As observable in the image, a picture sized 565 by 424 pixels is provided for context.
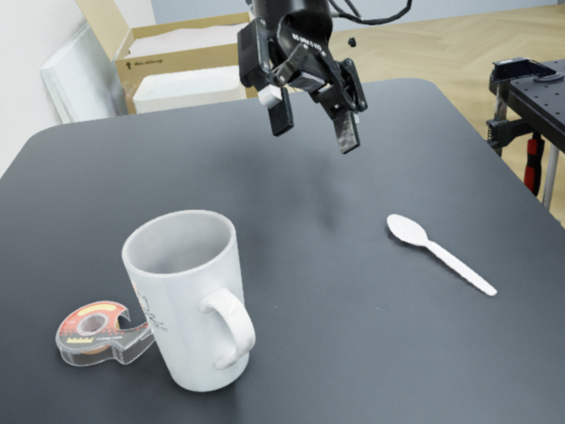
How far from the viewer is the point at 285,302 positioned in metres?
0.545

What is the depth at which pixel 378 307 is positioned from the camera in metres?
0.525

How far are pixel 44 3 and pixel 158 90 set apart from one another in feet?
1.999

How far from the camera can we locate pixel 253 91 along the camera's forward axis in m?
2.277

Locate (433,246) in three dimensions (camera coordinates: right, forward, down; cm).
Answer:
(15.2, 57.7, 3.5)

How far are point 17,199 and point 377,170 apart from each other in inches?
19.37

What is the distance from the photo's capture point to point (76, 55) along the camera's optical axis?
2.171m

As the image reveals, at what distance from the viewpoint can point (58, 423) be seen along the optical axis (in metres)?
0.453

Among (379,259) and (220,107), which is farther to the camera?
(220,107)

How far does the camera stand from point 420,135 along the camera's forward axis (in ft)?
2.666

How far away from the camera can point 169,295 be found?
398 mm

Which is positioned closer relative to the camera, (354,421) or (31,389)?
(354,421)

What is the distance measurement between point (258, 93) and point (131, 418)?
29.0 centimetres

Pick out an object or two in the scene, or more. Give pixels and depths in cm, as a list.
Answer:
- white mug [196, 258]: 47.8 cm
- white spoon [404, 233]: 61.3 cm

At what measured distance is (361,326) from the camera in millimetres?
507

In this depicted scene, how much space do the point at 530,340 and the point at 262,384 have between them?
223 millimetres

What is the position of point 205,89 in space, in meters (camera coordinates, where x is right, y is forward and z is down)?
(-0.246, 1.825, -0.390)

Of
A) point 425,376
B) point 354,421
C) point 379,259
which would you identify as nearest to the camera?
point 354,421
